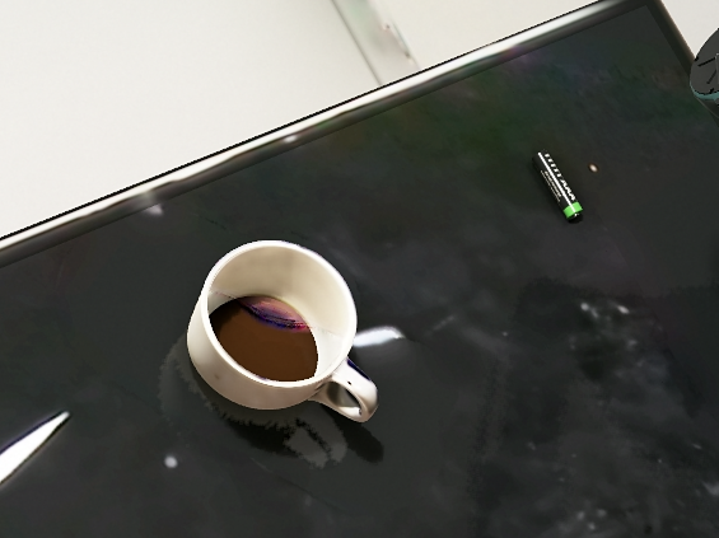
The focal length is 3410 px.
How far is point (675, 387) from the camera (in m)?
1.995
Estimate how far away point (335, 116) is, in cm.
201.5
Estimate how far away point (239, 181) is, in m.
1.987
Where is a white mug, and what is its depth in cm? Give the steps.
Location: (272, 355)
Opposite edges: (278, 409), (298, 244)
Span in the image = √((298 − 278)² + (409 − 244)²) = 166 px
Actual span ≈ 9.3 cm
Distance = focal length × actual span ÷ span in the image = 3410 × 9.3 ÷ 166 = 191.0 cm
